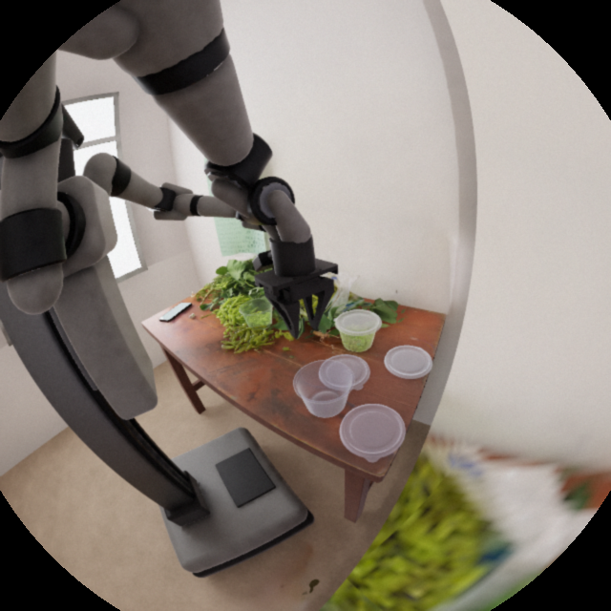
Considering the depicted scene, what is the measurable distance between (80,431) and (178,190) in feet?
2.199

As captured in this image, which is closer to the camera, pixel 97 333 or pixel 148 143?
pixel 97 333

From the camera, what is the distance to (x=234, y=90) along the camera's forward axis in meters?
0.121

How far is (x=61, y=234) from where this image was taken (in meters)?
0.169

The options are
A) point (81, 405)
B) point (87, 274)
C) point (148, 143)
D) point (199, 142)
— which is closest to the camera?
point (199, 142)

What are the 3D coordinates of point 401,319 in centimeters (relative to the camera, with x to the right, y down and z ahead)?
(30.0, 4.3, 72.8)

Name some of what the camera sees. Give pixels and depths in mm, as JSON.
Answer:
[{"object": "translucent lid", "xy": [398, 362], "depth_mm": 555}, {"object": "clear tub", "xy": [317, 376], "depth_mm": 507}]

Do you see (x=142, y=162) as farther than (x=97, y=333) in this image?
Yes

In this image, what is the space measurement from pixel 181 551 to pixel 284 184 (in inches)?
38.15

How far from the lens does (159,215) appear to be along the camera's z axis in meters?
0.598

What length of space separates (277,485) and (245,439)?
0.237 m

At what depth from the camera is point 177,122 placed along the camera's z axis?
12.8cm

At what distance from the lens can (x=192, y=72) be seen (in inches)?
3.23

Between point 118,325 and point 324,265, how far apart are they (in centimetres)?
33.5

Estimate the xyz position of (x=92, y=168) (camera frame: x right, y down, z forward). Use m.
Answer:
(-0.430, -0.276, 0.306)

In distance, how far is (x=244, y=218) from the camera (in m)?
0.282

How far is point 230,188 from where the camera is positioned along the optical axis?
0.235 m

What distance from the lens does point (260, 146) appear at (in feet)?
0.722
